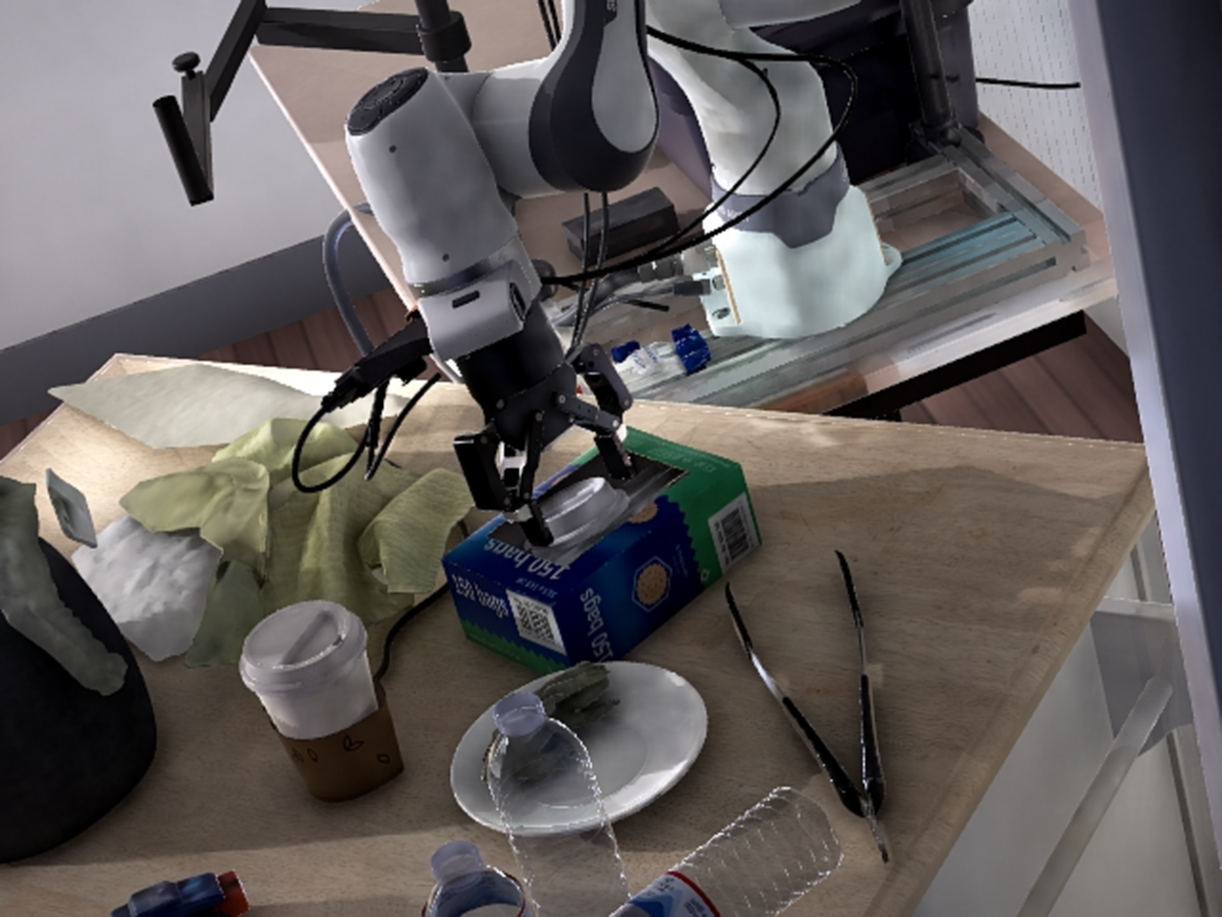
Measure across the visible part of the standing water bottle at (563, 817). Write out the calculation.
Physical span: about 6.3 cm
Opposite edges: (508, 837), (605, 804)
Span in pixels = sqrt((605 - 508)^2 + (837 - 804)^2) = 102 px
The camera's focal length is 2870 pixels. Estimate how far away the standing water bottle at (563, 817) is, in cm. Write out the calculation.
Distance = focal length * physical span / span in pixels = 2870 * 6.3 / 102 = 177.3 cm
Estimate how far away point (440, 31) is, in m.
2.582
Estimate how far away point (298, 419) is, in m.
2.441
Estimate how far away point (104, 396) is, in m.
2.600
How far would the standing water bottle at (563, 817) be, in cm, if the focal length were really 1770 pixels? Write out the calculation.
Distance = focal length * physical span / span in pixels = 1770 * 6.3 / 102 = 109.3 cm
